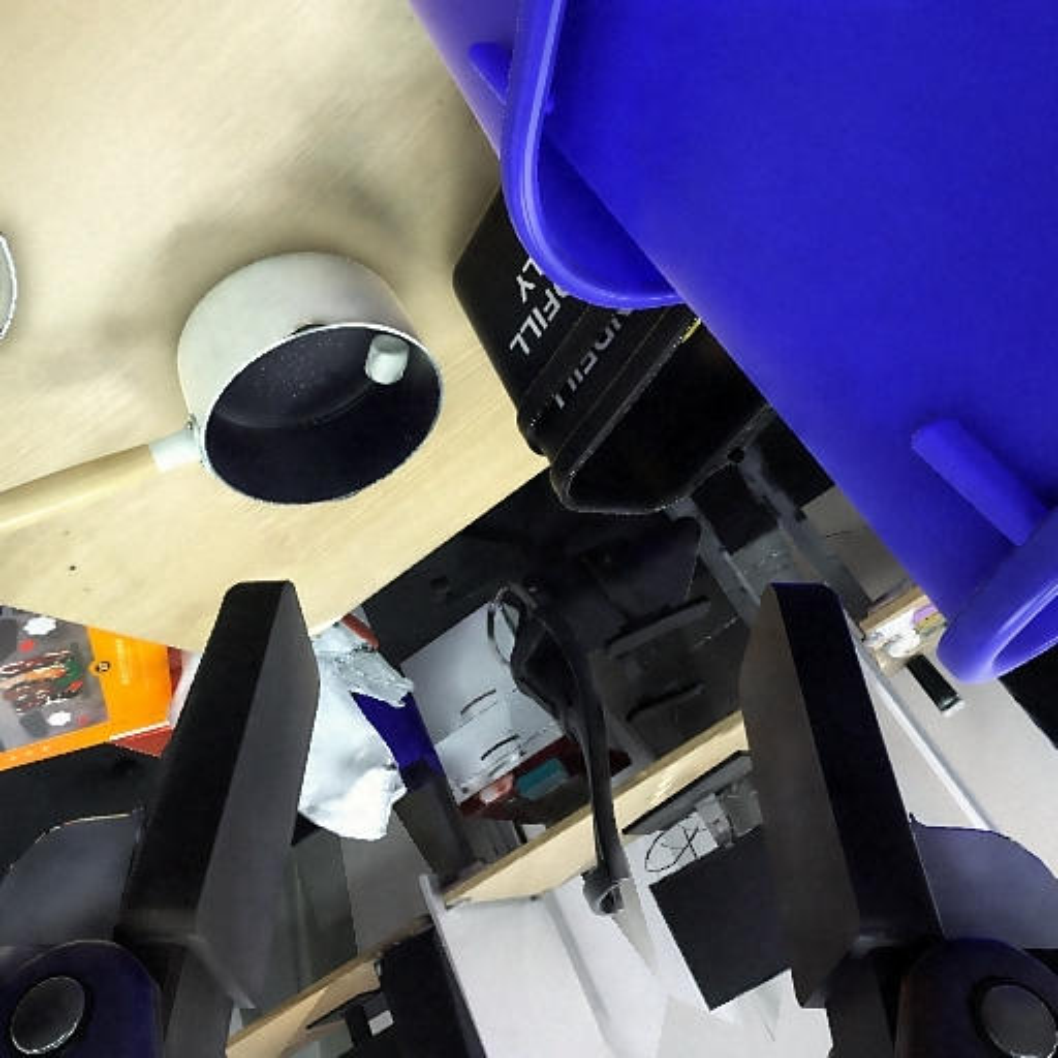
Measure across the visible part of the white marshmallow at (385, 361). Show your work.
Physical size ≈ 3.4 cm
Endpoints: (380, 382), (393, 337)
Size in pixels = √((393 - 380)² + (382 - 337)²) = 47 px
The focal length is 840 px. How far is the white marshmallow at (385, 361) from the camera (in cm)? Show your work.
Depth = focal length · physical size / size in pixels = 840 · 3.4 / 47 = 60.8 cm
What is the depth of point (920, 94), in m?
0.123
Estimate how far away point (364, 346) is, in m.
0.624
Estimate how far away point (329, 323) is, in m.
0.499
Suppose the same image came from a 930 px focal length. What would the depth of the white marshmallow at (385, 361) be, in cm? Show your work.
Depth = focal length · physical size / size in pixels = 930 · 3.4 / 47 = 67.3 cm
